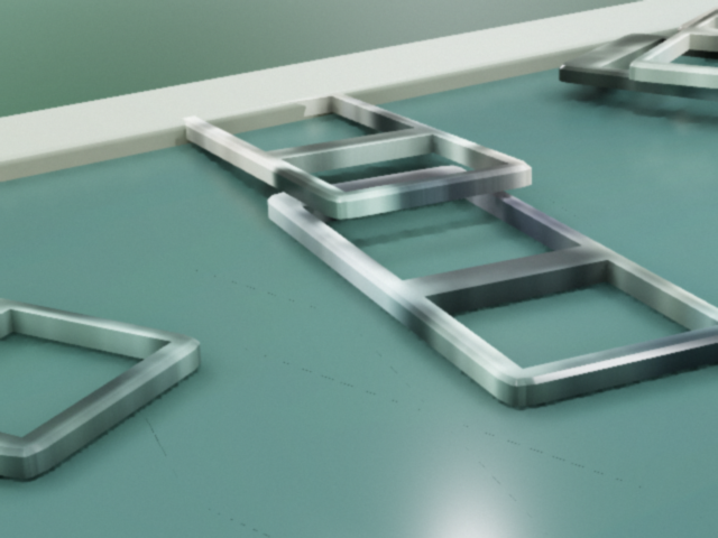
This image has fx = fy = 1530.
Looking at this photo, is the spot at pixel 578,291 or the spot at pixel 285,454 farther from where the picture was taken?
The spot at pixel 578,291.
is the spot at pixel 434,348 nearer to camera compared to the spot at pixel 221,72
Write 1 for yes and 0 for no.
1
Let me know the depth of the spot at pixel 653,381. I need it in mm.
284 mm.
Please compute the straight-line distance between the spot at pixel 285,454 and the spot at pixel 659,481. I need it in mm.
63 mm.
is the camera less than 200 mm away from the spot at pixel 620,103
Write 1 for yes and 0 for no.
0
From where this photo was taken, how far away is the spot at pixel 659,481 in mm?
249 mm.
Compute the norm of the vector from the spot at pixel 578,291 to the spot at pixel 221,72. I need it in mm.
217 mm.
